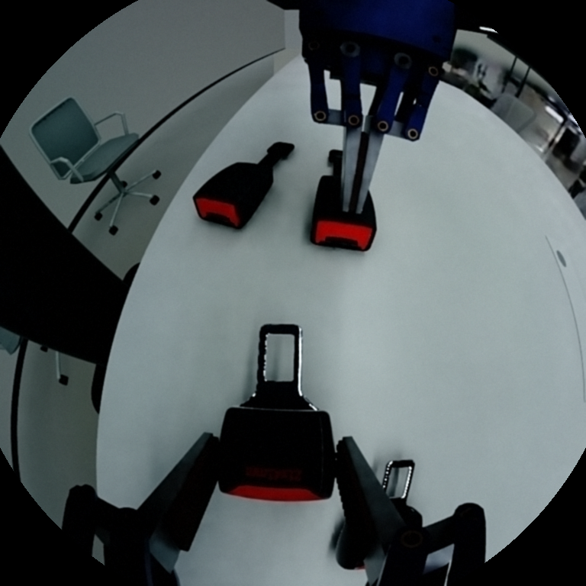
The distance from the camera to pixel (353, 404) is 13 cm.
Measured from the camera, the closer of pixel (336, 366) and the black seat belt buckle near (242, 186) is pixel (336, 366).
The camera's distance to pixel (69, 302) comes out to 17 cm.
Pixel (460, 231) appears at a camera distance of 20 cm.
Taking depth into account, pixel (451, 123) and the black seat belt buckle near (242, 186) are 61 cm apart.
distance from pixel (460, 231) to pixel (336, 366) is roughly 20 cm
Measured point to point, pixel (353, 404) and pixel (439, 442) are 8 cm apart.
Along the camera's viewing axis, pixel (439, 442) is 12 cm out.
